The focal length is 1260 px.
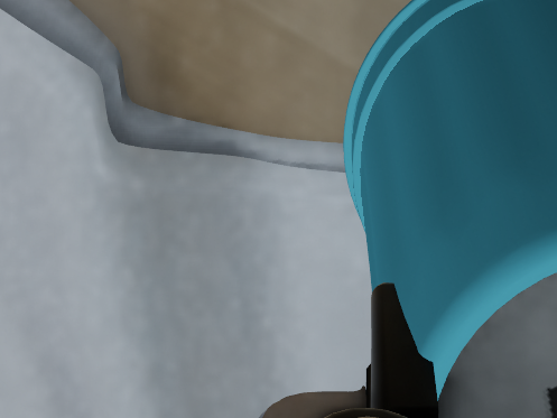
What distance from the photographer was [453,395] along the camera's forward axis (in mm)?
138

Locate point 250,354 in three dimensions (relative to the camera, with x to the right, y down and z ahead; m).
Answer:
(-0.006, 0.033, 0.286)

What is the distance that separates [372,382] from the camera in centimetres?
13.6

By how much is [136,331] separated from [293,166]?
0.161 ft

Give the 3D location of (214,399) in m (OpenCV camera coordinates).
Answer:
(-0.014, 0.043, 0.282)

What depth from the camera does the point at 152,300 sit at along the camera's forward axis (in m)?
0.267

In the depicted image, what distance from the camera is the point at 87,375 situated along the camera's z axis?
273 mm

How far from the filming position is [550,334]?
0.135 meters

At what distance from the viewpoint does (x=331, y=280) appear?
28.3 cm

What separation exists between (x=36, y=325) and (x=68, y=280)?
1.12 inches

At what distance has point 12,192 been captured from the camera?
0.883 feet

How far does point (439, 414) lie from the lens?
0.456 feet

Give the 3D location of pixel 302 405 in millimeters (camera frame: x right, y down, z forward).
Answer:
(3, 21, 134)

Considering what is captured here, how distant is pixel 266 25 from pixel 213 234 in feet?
0.152

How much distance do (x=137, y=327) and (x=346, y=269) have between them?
0.049 m

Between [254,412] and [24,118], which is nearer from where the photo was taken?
[24,118]

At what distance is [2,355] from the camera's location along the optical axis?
0.296 metres

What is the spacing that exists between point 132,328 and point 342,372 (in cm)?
5.3

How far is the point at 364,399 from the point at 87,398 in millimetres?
153
